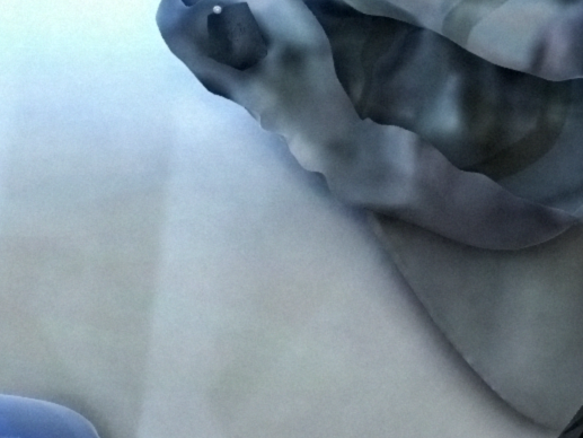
(1) Give me the depth of the grey cap located at x=547, y=128. [centimeters] Round it. Just the number.
Solution: 49
(2) camera to the spot at x=557, y=78 distance pls
[centimeters] Round it. Just the number.
Solution: 47
(3) Depth of the spot at x=259, y=26 from the viewer in centimeters? Round it. Just the number.
Solution: 47
(4) The spot at x=382, y=33: less than 100 cm from camera? (Y/N)
Solution: Y
(5) Is the spot at x=582, y=290 less than 20 cm from the camera? (Y/N)
Solution: N
